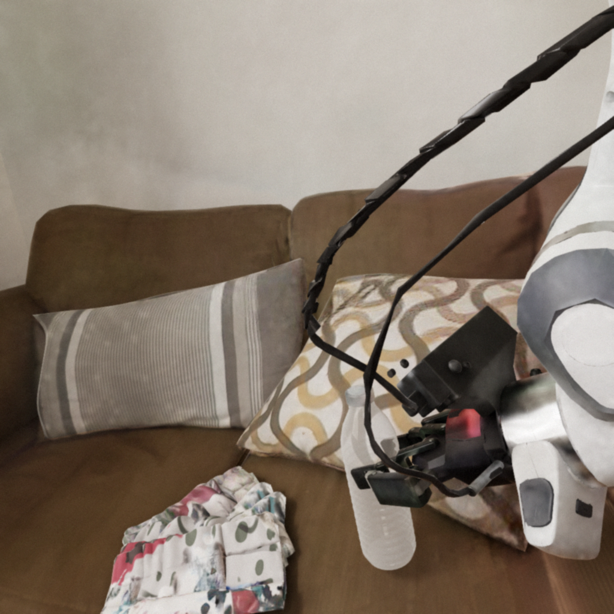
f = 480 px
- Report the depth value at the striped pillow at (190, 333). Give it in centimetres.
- Approximately 94.9 cm.
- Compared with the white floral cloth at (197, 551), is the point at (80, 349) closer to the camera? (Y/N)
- N.
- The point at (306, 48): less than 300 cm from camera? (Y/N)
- Y.
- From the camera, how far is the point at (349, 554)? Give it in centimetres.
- Approximately 55.8 cm.
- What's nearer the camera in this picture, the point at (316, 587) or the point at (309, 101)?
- The point at (316, 587).
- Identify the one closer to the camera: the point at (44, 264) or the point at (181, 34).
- The point at (44, 264).
